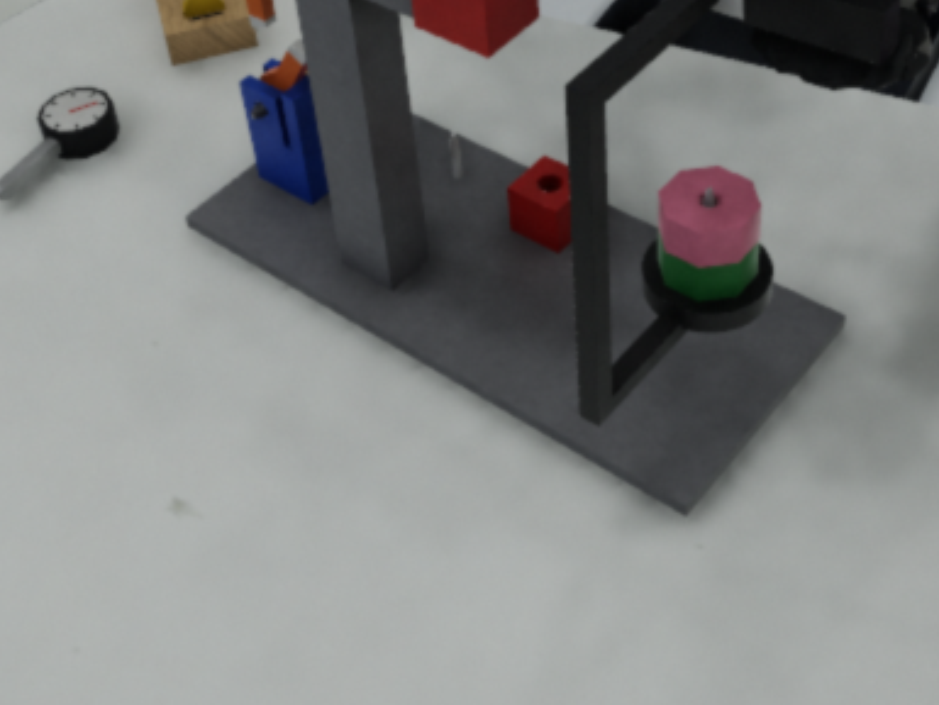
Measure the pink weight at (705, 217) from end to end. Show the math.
Real size: about 4.2 cm
Endpoints: (659, 217), (760, 217)
Size in the image = 760 - 659 = 101 px
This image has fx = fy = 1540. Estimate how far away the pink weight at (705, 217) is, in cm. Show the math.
Depth = focal length * real size / size in the image = 1540 * 4.2 / 101 = 64.0 cm
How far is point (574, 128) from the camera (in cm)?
53.6
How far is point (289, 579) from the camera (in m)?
0.675
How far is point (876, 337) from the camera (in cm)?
74.9
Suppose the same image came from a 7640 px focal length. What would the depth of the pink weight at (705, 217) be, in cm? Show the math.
Depth = focal length * real size / size in the image = 7640 * 4.2 / 101 = 317.7 cm
